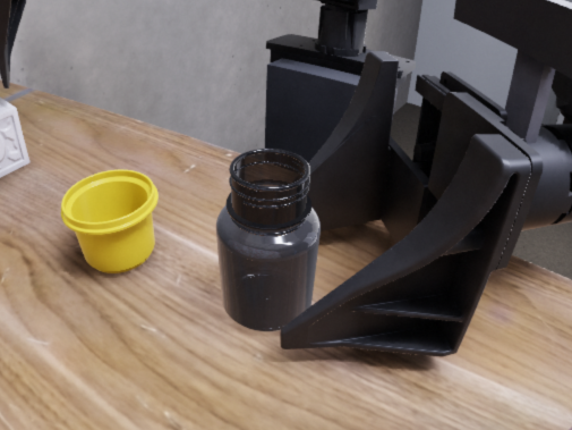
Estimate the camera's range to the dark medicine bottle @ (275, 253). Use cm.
~17.9 centimeters
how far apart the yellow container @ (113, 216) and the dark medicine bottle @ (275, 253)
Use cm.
~13.3 centimeters
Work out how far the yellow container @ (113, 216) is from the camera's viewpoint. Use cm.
~26.2 centimeters
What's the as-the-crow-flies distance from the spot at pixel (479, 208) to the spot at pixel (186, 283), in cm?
~15.9 centimeters
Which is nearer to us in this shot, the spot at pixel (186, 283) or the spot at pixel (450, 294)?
the spot at pixel (450, 294)
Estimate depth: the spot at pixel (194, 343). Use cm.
~20.4 centimeters
